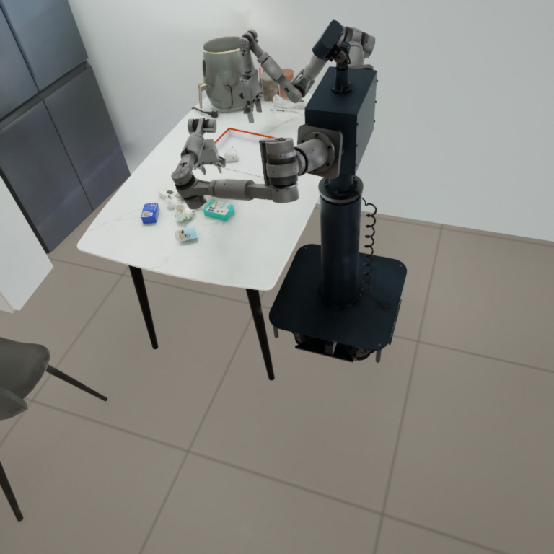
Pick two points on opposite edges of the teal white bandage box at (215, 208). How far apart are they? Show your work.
True size ≈ 10.7 cm
Endpoints: (205, 206), (232, 213)
Size in the image = √((232 - 205)² + (213 - 206)²) = 28 px
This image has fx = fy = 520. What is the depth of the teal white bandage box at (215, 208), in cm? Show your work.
Depth = focal length × true size / size in the image = 520 × 10.7 / 28 = 198.7 cm
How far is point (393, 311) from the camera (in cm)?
220.9
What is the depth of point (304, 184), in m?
2.08
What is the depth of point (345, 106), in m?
1.52
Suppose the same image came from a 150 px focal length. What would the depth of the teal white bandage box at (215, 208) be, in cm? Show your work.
Depth = focal length × true size / size in the image = 150 × 10.7 / 28 = 57.3 cm
